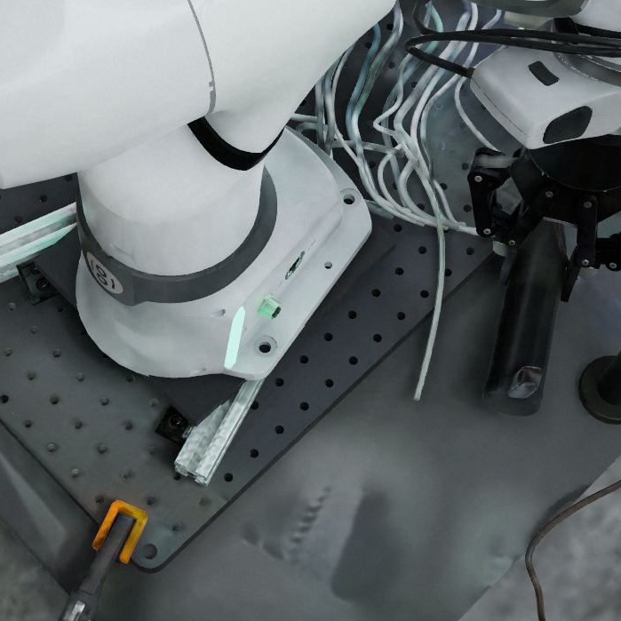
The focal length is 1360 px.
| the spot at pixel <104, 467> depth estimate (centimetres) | 95 |
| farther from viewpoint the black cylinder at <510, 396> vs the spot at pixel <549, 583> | spot at pixel <549, 583> |
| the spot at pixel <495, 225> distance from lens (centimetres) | 97 |
